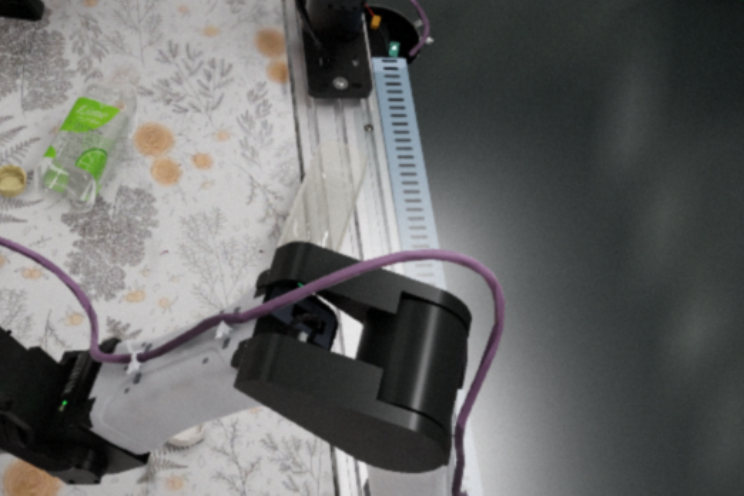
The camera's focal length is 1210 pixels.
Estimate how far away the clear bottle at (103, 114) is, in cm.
124.8
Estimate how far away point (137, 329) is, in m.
1.107
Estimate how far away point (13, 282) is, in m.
1.112
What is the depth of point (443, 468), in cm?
74.7
